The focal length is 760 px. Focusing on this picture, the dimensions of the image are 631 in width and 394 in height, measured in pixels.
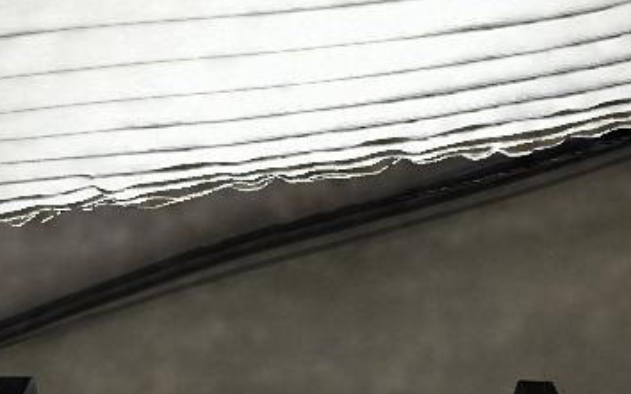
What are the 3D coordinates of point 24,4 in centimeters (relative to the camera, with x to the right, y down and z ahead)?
(-7.2, -4.8, 18.4)

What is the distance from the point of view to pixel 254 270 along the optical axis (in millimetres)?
445

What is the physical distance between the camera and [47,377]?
43.8 centimetres

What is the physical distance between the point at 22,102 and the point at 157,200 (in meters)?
0.084

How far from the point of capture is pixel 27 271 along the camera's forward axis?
1.504 feet

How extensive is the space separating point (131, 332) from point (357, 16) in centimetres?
30.3

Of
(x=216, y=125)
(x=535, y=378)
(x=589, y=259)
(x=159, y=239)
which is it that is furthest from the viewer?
(x=159, y=239)

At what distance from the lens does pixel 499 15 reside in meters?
0.198

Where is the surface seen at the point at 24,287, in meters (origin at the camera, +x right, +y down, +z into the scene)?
(-0.183, 0.057, 0.468)

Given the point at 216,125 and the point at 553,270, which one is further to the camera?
the point at 553,270

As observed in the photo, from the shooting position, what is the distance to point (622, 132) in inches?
17.10

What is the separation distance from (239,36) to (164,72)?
23 millimetres

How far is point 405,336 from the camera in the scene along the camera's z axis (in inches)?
15.02

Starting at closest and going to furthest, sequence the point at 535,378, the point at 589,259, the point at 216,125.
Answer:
1. the point at 216,125
2. the point at 535,378
3. the point at 589,259

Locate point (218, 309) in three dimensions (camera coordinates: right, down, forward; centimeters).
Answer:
(-5.6, 6.4, 43.1)

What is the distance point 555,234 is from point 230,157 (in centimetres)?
21.6

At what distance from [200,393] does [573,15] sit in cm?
27.9

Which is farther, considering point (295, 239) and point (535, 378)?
point (295, 239)

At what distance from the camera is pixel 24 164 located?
234 mm

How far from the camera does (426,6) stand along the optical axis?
191 millimetres

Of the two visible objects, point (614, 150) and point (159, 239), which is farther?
point (159, 239)

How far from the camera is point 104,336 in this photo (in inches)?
17.54
